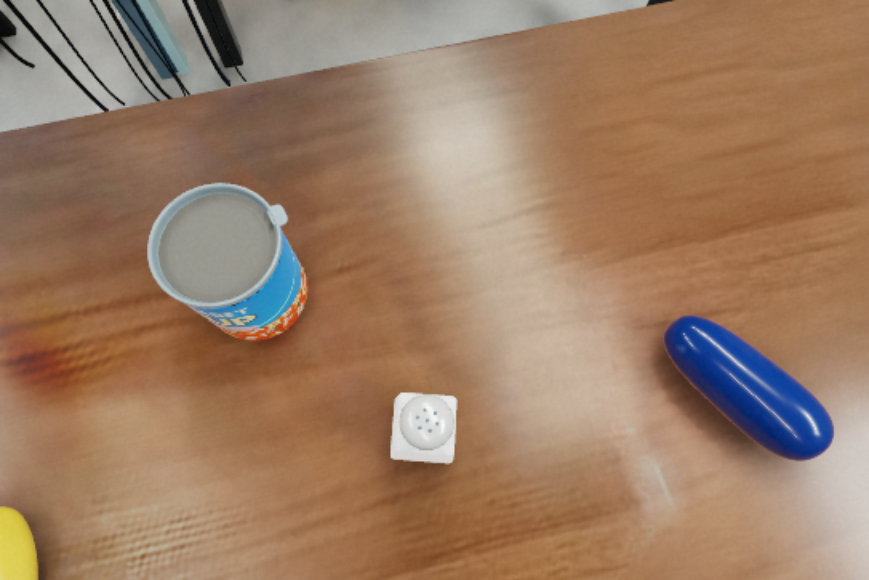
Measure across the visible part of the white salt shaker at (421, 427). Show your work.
True span ≈ 3.3 cm
Edge pixels: (392, 425), (456, 430)
Span in pixels = sqrt((456 - 392)^2 + (430 - 425)^2) = 64 px
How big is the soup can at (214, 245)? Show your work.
True span ≈ 6.7 cm
Edge pixels: (185, 304), (243, 187)
Span in pixels = sqrt((243 - 185)^2 + (304 - 187)^2) = 131 px
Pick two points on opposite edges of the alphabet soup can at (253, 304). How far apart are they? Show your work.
True span ≈ 6.0 cm
Edge pixels: (223, 329), (301, 266)
Span in pixels = sqrt((301 - 223)^2 + (329 - 266)^2) = 100 px
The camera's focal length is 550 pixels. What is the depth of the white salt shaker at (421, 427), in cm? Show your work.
Depth = focal length * true span / span in pixels = 550 * 3.3 / 64 = 28.4 cm
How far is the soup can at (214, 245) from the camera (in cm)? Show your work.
Depth = focal length * true span / span in pixels = 550 * 6.7 / 131 = 28.1 cm
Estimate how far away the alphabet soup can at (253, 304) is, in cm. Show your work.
Depth = focal length * true span / span in pixels = 550 * 6.0 / 100 = 33.0 cm
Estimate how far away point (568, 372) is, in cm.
34.4
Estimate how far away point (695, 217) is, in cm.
37.5
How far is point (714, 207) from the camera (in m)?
0.377
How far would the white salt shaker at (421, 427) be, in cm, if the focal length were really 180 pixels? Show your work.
Depth = focal length * true span / span in pixels = 180 * 3.3 / 64 = 9.3 cm
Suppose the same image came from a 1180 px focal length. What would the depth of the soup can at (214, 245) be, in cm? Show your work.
Depth = focal length * true span / span in pixels = 1180 * 6.7 / 131 = 60.4 cm
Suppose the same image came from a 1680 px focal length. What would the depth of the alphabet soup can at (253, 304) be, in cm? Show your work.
Depth = focal length * true span / span in pixels = 1680 * 6.0 / 100 = 100.8 cm
